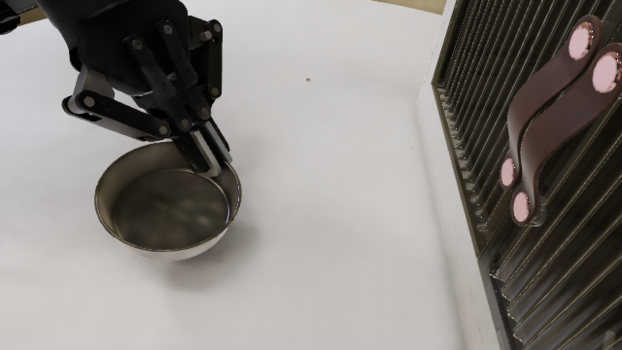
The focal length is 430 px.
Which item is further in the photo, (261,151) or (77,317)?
(261,151)

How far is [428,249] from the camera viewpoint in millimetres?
329

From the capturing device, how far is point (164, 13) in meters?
0.285

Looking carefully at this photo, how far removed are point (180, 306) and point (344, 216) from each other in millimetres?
140

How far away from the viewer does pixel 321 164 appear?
38.8 centimetres

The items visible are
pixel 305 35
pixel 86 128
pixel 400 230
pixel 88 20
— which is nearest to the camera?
pixel 88 20

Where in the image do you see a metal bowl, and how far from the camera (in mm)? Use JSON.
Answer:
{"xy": [191, 205], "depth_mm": 315}

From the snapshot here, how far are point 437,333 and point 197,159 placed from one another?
200mm

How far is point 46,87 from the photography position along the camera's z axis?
444 mm

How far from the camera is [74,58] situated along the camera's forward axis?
25.7 centimetres

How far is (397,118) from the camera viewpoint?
0.444 metres

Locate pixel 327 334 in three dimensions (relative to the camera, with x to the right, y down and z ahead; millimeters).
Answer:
(10, 102, 277)

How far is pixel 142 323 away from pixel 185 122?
0.133m

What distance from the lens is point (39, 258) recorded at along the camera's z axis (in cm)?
30.3

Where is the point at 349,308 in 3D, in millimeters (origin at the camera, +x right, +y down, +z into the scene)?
(26, 90, 291)

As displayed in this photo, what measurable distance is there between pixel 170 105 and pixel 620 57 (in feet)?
0.794

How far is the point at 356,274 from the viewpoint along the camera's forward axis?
12.19 inches

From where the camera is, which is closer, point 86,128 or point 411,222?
point 411,222
